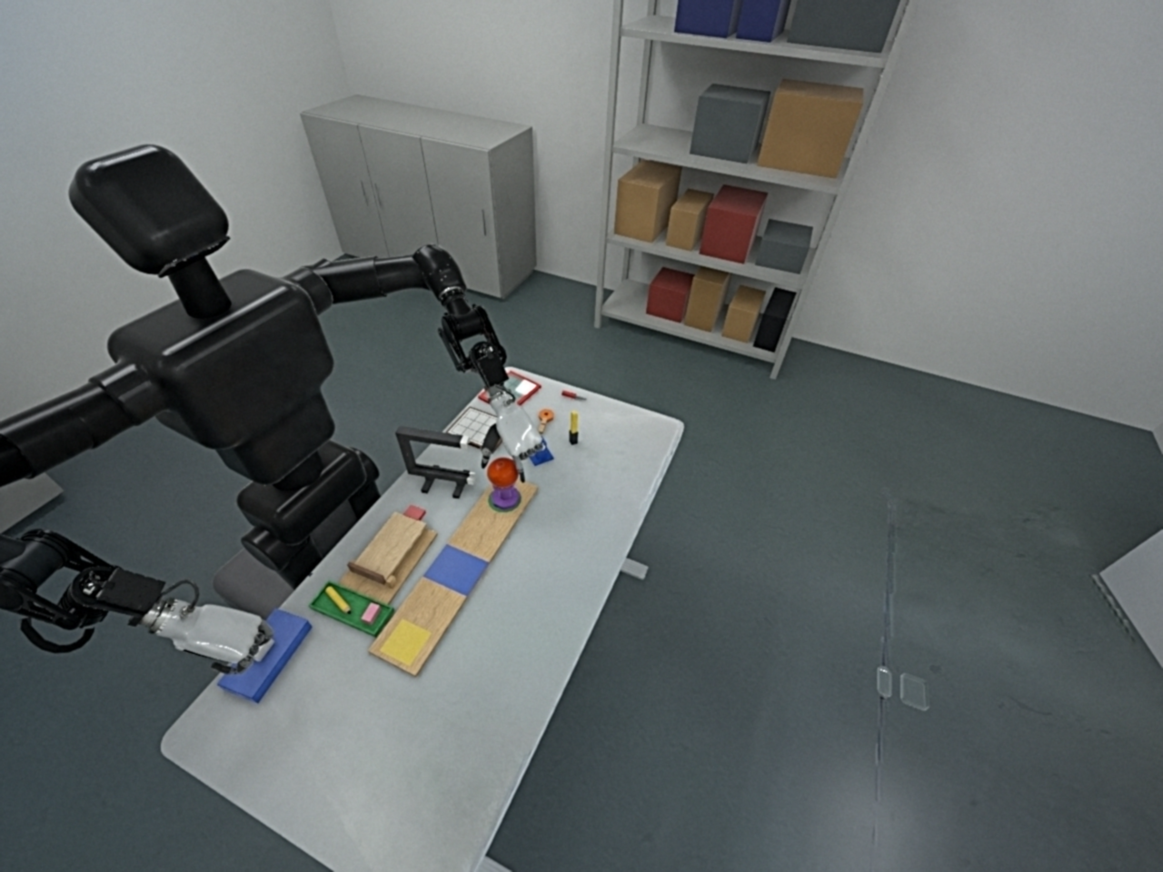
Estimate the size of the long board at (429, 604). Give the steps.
Physical size: about 39.5 cm
Opposite edges: (391, 664), (494, 506)
Size in the image = sqrt((494 - 391)^2 + (664 - 506)^2) = 189 px
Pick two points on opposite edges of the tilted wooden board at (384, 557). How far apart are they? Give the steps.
Physical size: about 28.1 cm
Opposite edges: (341, 622), (419, 507)
Size in the image = sqrt((419 - 341)^2 + (622 - 507)^2) = 139 px
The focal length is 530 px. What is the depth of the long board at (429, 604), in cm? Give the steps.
Distance = focal length * physical size / size in the image = 530 * 39.5 / 189 = 110.8 cm
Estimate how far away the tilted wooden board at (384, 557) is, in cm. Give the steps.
Distance = focal length * physical size / size in the image = 530 * 28.1 / 139 = 107.1 cm
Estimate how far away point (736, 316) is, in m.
2.686
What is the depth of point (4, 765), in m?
1.446
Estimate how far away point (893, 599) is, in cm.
188.0
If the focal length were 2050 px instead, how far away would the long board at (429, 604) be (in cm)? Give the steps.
Distance = focal length * physical size / size in the image = 2050 * 39.5 / 189 = 428.4 cm
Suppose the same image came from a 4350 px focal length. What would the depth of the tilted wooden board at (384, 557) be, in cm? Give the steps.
Distance = focal length * physical size / size in the image = 4350 * 28.1 / 139 = 879.4 cm
